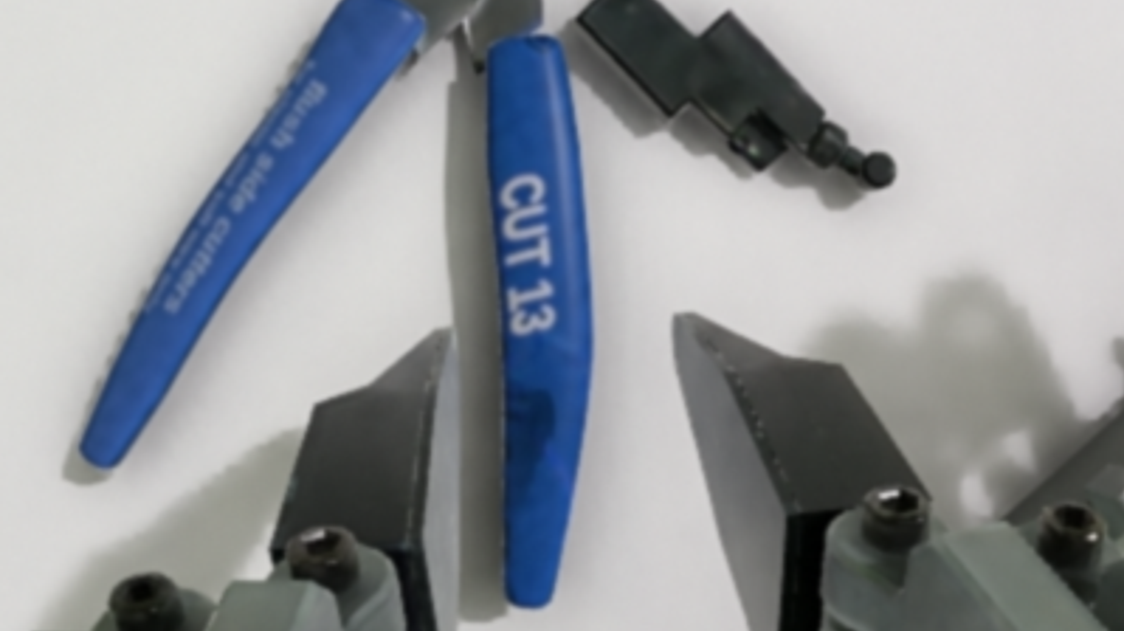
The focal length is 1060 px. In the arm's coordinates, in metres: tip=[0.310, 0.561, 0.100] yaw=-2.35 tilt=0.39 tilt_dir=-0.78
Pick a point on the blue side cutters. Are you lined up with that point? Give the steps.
Blue side cutters: pixel (528, 170)
Where the gripper would land: (558, 337)
Error right in the image ≈ -0.003 m
Error up in the image ≈ 0.027 m
Image right, in the arm's axes = (cos(yaw), sin(yaw)) = (cos(-2.35), sin(-2.35)) = (-0.703, -0.711)
Image up, in the arm's axes = (-sin(yaw), cos(yaw)) = (0.711, -0.703)
Move = error right * image right + error up * image up = -0.003 * (-0.703, -0.711) + 0.027 * (0.711, -0.703) = (0.021, -0.017) m
New position = tip + move = (0.310, 0.561) + (0.021, -0.017) = (0.331, 0.544) m
Length of the move = sqrt(0.021^2 + (-0.017)^2) = 0.027 m
Lined up (within 0.02 m)? 0.027 >= 0.02, so no
